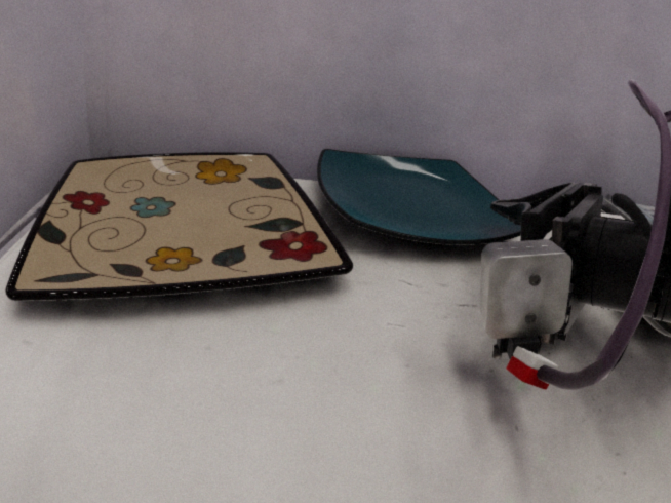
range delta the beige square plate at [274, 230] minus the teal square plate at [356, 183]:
-10.1 centimeters
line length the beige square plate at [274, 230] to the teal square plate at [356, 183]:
13.1 centimeters
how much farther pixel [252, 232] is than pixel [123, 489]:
15.6 centimeters
